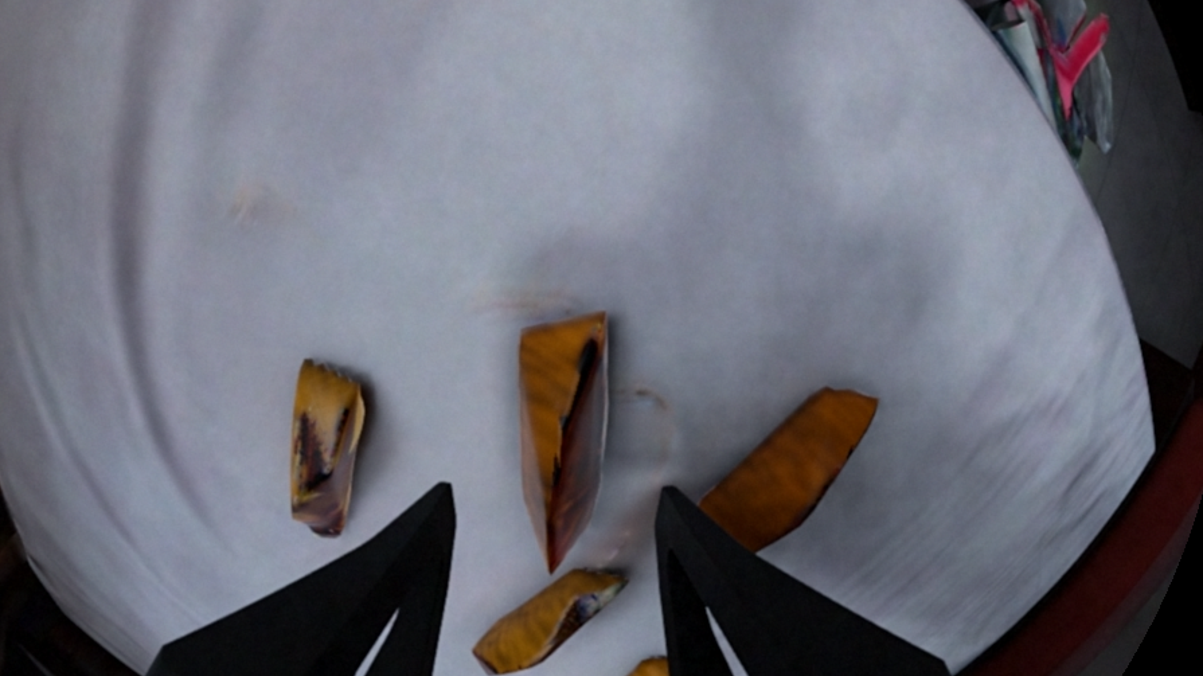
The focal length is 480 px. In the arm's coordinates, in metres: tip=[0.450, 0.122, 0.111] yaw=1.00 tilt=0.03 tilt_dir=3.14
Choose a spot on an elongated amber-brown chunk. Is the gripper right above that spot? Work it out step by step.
Elongated amber-brown chunk: pixel (573, 477)
Going straight down, the gripper lands at: (557, 473)
Offset right in the image ≈ 0.003 m
Offset up in the image ≈ -0.007 m
Image right, in the arm's axes = (cos(yaw), sin(yaw)) = (cos(1.00), sin(1.00)) = (0.540, 0.841)
Image up, in the arm's axes = (-sin(yaw), cos(yaw)) = (-0.841, 0.540)
Move = offset right × image right + offset up × image up = 0.003 × (0.540, 0.841) + (-0.007) × (-0.841, 0.540) = (0.008, -0.001) m
Goal = tip + move = (0.450, 0.122) + (0.008, -0.001) = (0.458, 0.121) m
Length of the move = √(0.008² + (-0.001)²) = 0.008 m
Lined up (within 0.02 m)? 0.008 < 0.02, so yes
